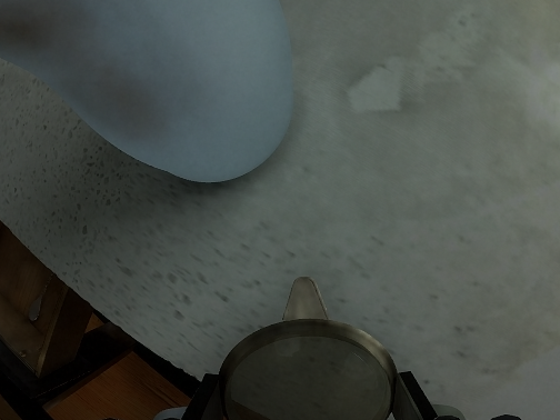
Query: Estimate the camera's range to the small strainer at pixel (327, 395). Use mm.
Result: about 111 millimeters
Query: what is distance of pixel (206, 396) to the camera
Use mm.
Result: about 118 millimeters
Query: How much distance lies between the silver cylinder at pixel (207, 19) and pixel (476, 257), point to point? Use mm.
Result: about 175 millimeters
Query: Looking from the camera, how much further away is pixel (476, 257) than pixel (401, 395)? Use mm.
Result: about 48 millimeters
Query: Looking at this photo, what's the depth of the silver cylinder at pixel (207, 19)? Use mm.
Result: about 62 millimeters
Query: Find the depth of pixel (180, 317). Use mm.
Result: about 176 millimeters
Query: Depth reading at pixel (99, 113)? Use mm.
Result: about 78 millimeters
Query: How far away from the viewer does pixel (550, 175) sit? Use mm.
Result: about 167 millimeters
